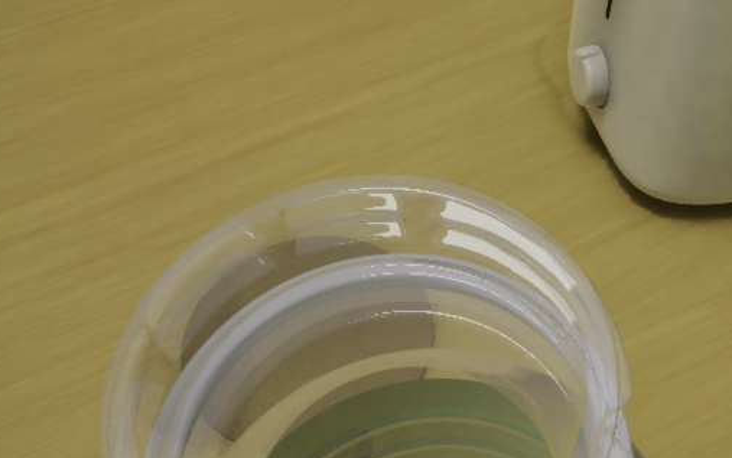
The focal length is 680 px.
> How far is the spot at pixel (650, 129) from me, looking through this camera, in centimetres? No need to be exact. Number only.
27
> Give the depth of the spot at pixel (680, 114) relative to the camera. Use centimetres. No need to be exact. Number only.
25
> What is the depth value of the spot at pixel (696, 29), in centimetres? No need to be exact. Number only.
23
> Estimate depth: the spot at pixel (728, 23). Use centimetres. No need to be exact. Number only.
22
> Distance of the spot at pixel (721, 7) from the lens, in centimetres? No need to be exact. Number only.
22
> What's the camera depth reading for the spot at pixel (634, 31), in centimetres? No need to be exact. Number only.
26
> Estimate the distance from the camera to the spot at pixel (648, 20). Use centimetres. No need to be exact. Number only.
25
